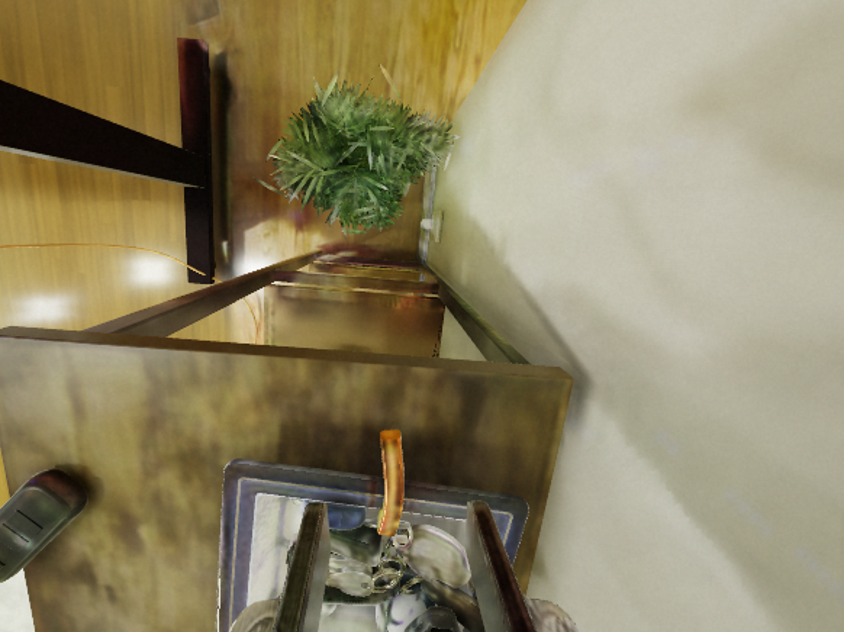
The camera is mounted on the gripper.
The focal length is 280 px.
The hand-frame displacement from the fingertips to the point at (x=572, y=141) is 12 cm right, 17 cm up and 11 cm forward.
The gripper's remaining advance to be level with the dark elongated rounded gadget near (x=36, y=500) is 5 cm.
Depth aside, aligning with the point at (x=110, y=522) needs a move of 19 cm left and 8 cm down.
To be in line with the dark elongated rounded gadget near (x=36, y=500), the fingertips should slide 21 cm left.
